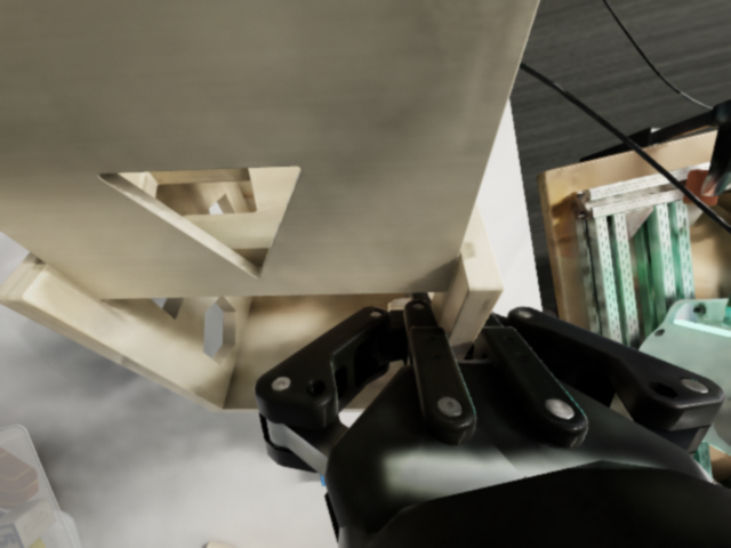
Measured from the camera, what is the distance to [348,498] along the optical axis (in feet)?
0.197

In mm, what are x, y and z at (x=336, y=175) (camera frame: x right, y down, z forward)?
(-6, -21, 64)

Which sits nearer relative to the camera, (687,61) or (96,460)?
(96,460)

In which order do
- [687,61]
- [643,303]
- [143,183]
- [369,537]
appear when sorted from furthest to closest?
[687,61] → [643,303] → [143,183] → [369,537]

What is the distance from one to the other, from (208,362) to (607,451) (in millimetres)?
178

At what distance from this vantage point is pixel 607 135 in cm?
128.5

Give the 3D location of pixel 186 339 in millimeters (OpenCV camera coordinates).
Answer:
(-91, 33, 154)

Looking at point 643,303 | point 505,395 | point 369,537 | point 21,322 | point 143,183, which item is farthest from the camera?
point 643,303

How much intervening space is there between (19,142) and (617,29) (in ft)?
6.172

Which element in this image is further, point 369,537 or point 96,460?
point 96,460

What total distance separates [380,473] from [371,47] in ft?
0.257

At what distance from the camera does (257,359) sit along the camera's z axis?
205 mm

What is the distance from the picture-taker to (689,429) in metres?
0.080

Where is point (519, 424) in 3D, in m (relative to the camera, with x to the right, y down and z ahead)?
(0.038, 0.037, 0.074)

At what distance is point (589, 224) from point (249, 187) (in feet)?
1.340

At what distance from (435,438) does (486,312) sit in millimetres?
37

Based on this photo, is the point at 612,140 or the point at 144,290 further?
the point at 612,140

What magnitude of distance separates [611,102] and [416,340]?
1.721m

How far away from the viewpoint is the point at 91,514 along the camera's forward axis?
1.102ft

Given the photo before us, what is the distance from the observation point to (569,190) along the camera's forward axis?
41.0cm

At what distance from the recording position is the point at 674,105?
1.268 m

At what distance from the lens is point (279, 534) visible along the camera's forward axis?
0.336m

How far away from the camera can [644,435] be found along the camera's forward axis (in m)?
0.072
